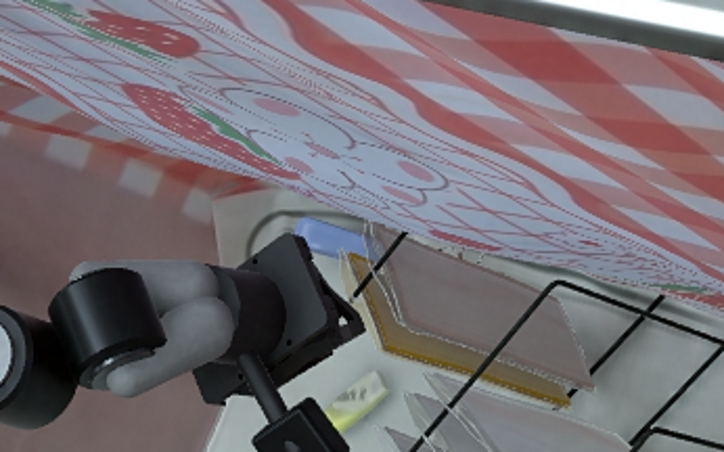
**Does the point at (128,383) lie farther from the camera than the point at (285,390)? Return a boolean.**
False

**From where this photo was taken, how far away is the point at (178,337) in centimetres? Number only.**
139

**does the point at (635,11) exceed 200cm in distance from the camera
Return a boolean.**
False

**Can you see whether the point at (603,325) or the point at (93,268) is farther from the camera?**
point at (603,325)

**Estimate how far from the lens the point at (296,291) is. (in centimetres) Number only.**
145

